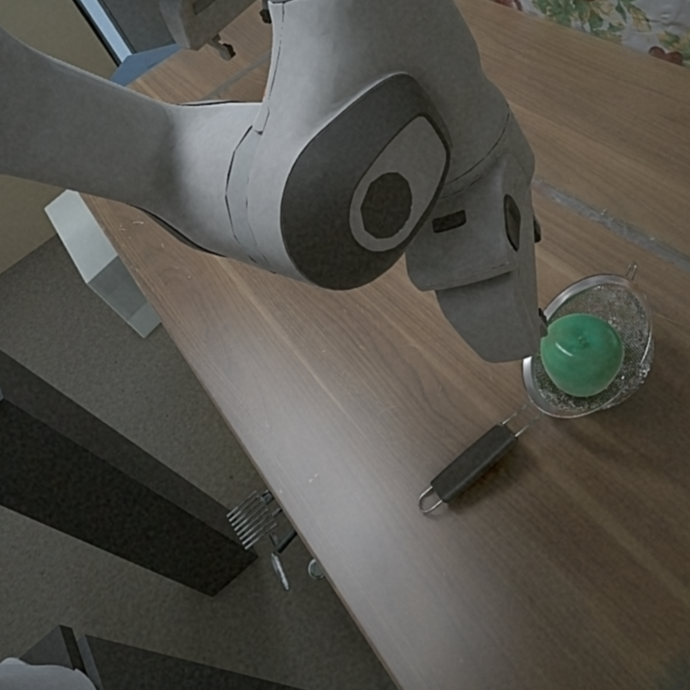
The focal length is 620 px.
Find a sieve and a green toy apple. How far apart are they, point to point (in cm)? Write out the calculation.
Sieve: pixel (457, 470), depth ≈ 57.4 cm
Green toy apple: pixel (576, 348), depth ≈ 54.3 cm
Gap in the image plane ≈ 15.2 cm
Depth gap = 57.4 - 54.3 = 3.1 cm
Straight-line distance = √(gap in the image plane² + depth gap²) = √(15.2² + 3.1²) = 15.5 cm
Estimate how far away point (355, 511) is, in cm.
59.8
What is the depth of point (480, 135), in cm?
34.9
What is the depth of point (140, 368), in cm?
197.1
